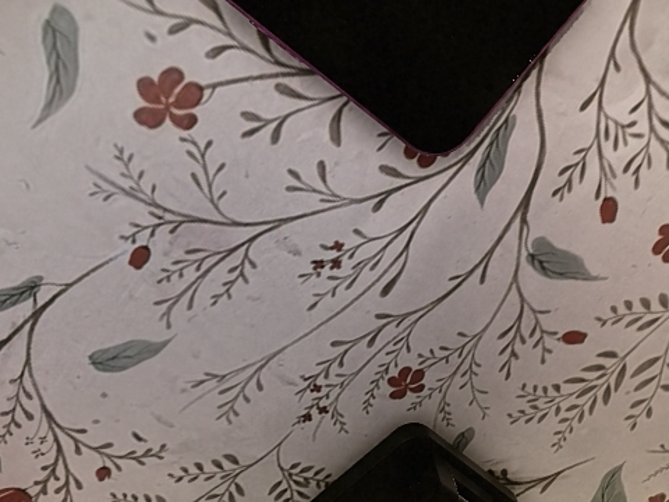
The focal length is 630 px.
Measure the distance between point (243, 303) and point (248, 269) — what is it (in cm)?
1.2

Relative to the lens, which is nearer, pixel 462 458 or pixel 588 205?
pixel 588 205

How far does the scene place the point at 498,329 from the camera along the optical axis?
21.8cm

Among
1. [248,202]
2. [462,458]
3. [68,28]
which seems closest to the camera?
[68,28]

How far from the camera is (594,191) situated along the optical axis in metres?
0.198

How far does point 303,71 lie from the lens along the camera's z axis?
17.3 centimetres

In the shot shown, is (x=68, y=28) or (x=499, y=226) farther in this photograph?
(x=499, y=226)

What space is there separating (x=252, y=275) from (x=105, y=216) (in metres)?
0.046

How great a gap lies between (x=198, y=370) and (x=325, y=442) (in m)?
0.056

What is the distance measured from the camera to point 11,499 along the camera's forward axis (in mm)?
227

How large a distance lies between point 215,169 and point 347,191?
0.039 m

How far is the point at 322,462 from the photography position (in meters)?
0.236

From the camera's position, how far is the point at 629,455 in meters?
0.253

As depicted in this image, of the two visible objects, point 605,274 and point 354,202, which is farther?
point 605,274

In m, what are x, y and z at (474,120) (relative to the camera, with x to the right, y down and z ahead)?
(0.039, -0.036, 0.171)

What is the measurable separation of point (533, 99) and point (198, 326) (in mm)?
125

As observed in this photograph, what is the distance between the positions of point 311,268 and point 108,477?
0.355 ft

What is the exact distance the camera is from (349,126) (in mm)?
181

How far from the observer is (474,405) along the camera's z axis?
232mm

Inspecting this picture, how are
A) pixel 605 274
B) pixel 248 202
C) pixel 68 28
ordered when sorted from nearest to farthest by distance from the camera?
1. pixel 68 28
2. pixel 248 202
3. pixel 605 274

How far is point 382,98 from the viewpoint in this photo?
16.6 cm

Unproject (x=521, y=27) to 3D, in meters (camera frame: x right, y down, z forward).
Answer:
(0.049, -0.058, 0.162)

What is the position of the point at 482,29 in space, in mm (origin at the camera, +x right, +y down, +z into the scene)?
(39, -57, 162)
